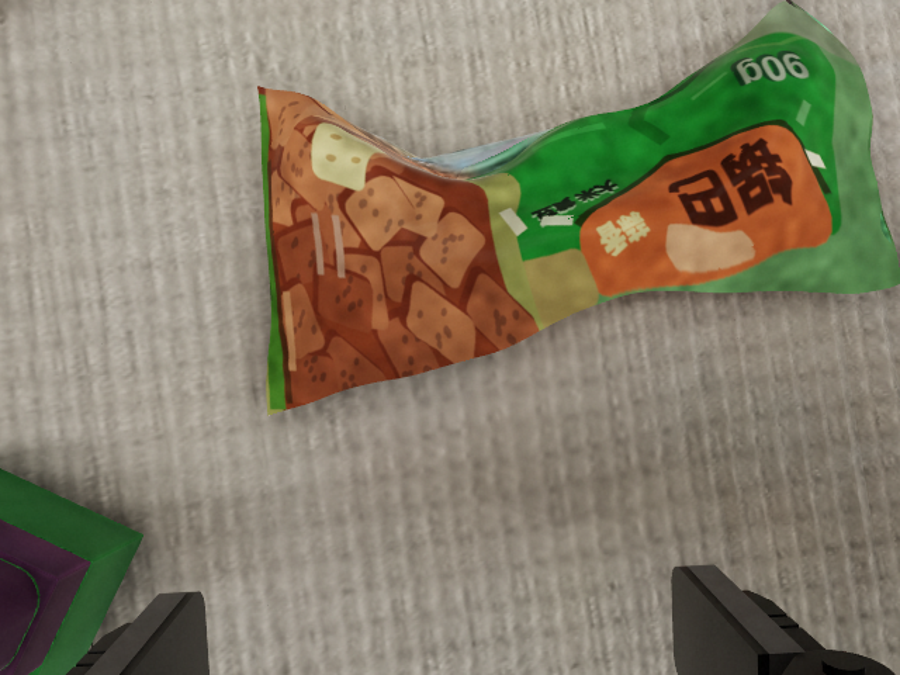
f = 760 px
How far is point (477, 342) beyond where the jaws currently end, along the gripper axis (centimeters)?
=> 8.7
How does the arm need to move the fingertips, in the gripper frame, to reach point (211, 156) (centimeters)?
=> left by 7.7, up by 10.8 and forward by 12.1
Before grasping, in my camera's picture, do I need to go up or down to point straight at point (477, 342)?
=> up
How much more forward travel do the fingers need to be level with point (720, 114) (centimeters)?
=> 8.4
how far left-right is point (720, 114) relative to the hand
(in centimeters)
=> right by 8.4
